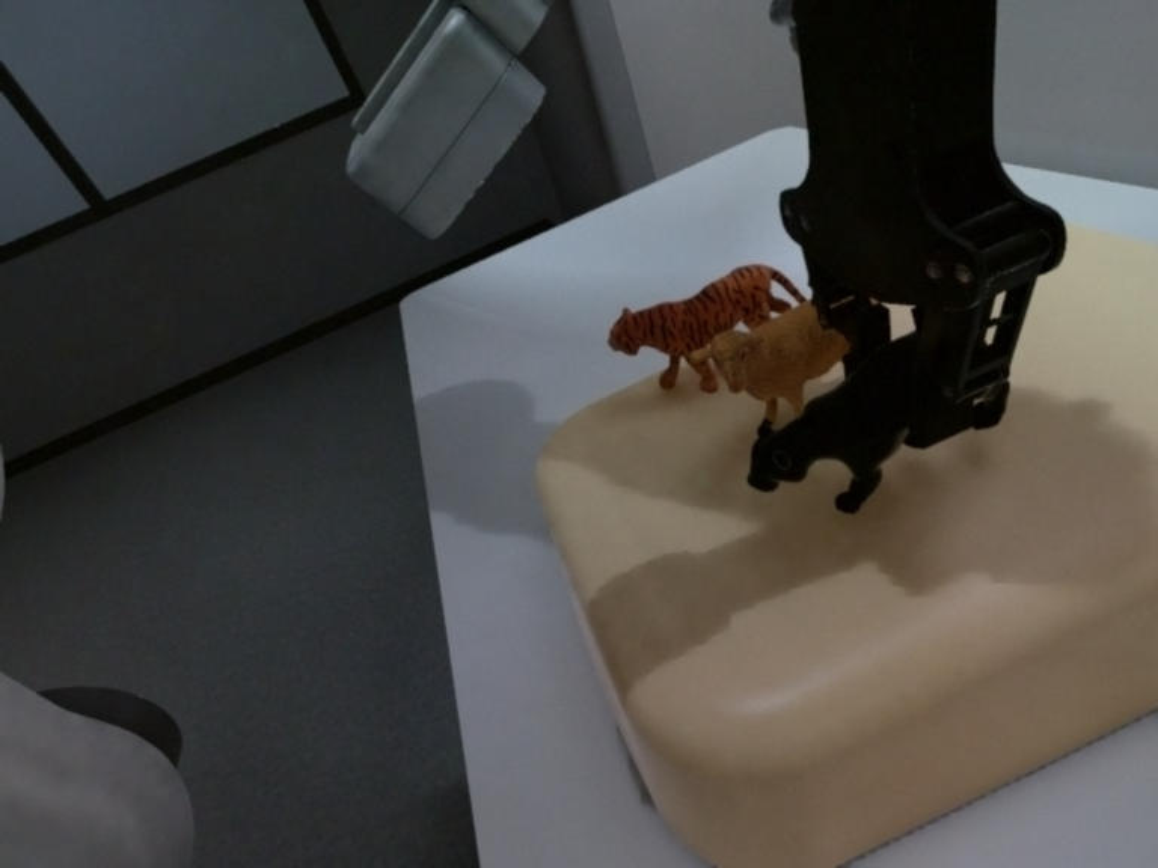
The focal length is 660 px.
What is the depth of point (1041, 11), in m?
0.549
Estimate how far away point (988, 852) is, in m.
0.224
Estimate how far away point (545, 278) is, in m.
0.790
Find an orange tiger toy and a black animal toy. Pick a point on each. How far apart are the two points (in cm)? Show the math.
Orange tiger toy: pixel (716, 305), depth: about 32.4 cm
Black animal toy: pixel (858, 413), depth: about 21.9 cm
Offset in the image plane: about 6.2 cm
Depth offset = 32.4 - 21.9 = 10.5 cm
Distance = sqrt(offset in the image plane^2 + depth offset^2) = sqrt(6.2^2 + 10.5^2) = 12.2 cm
